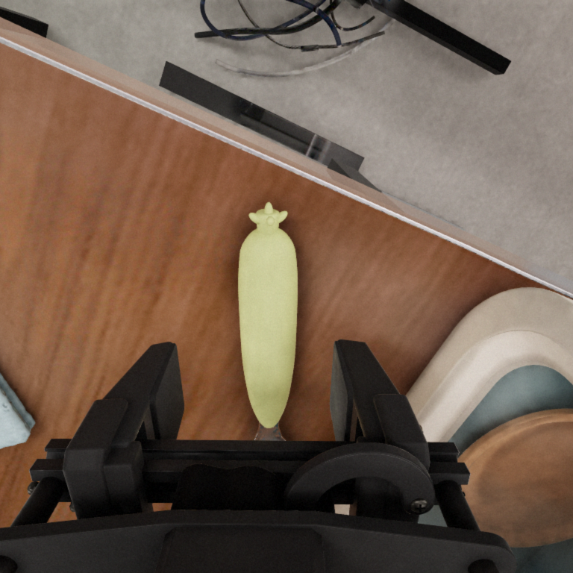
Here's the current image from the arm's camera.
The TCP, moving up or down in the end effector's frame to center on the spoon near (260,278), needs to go 24 mm up.
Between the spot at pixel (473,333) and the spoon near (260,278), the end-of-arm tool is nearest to the spoon near (260,278).
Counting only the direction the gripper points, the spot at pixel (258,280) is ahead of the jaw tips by 21 mm.
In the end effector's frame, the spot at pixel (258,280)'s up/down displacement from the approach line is 23 mm up.
